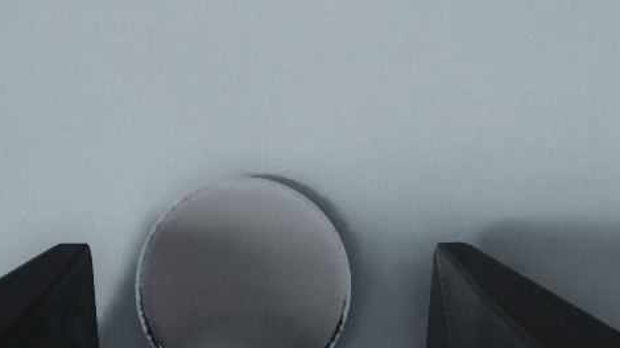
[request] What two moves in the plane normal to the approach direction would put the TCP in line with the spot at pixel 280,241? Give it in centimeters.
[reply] The planar move that aligns the end effector with the spot at pixel 280,241 is 0.2 centimetres to the right and 0.2 centimetres up.
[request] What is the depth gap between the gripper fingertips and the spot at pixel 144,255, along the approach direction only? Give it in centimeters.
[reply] Looking down the gripper's axis, the fingertips are behind the spot at pixel 144,255 by 0.5 centimetres.
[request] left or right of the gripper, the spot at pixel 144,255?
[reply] The lateral correction needed for the spot at pixel 144,255 is to the left.
